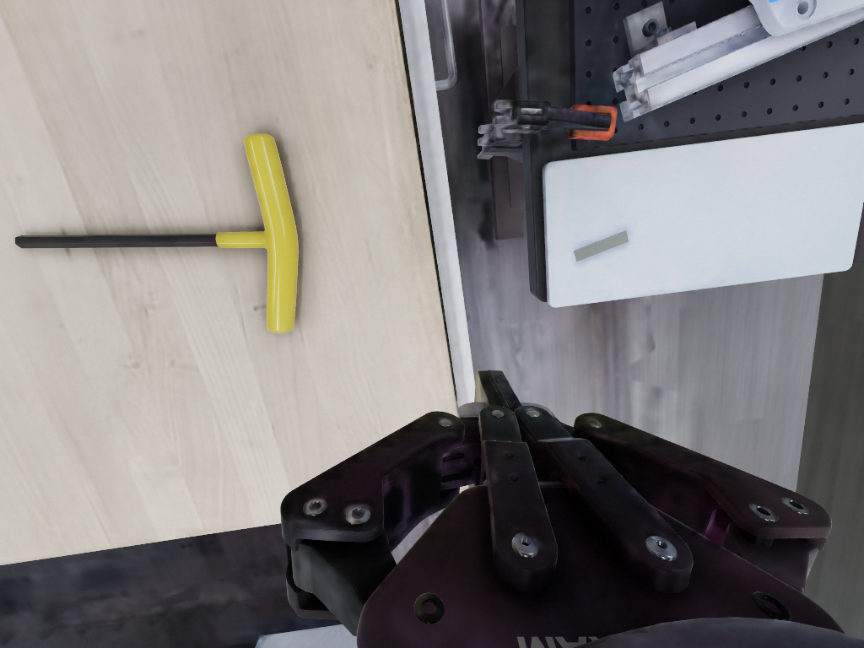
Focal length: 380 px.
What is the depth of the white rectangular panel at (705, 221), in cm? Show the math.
Physical size ≈ 15.3 cm
Endpoints: (696, 143), (714, 287)
Apparent size = √((714 - 696)² + (287 - 143)²) = 145 px
Distance from the camera = focal length · physical size / apparent size = 380 · 15.3 / 145 = 40.1 cm
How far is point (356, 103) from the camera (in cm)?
24.5
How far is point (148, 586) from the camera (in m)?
1.418
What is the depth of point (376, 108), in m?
0.246
